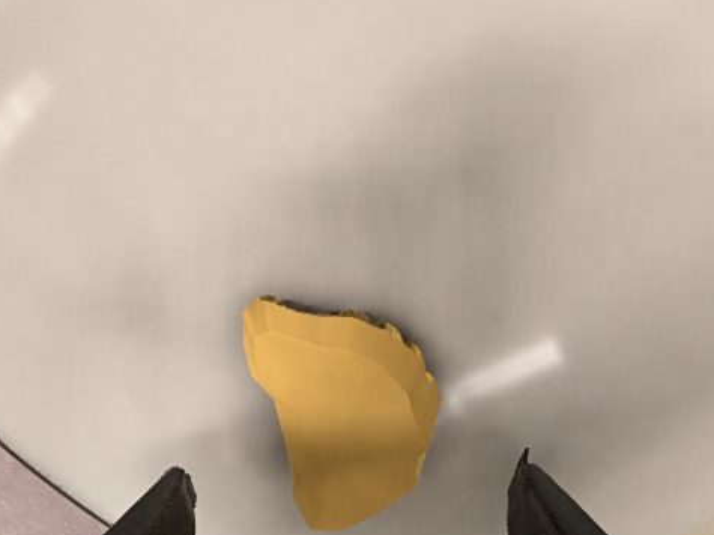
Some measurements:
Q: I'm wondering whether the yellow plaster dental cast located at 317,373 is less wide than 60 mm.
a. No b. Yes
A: b
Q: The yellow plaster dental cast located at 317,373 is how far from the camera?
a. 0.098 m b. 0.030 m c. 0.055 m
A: a
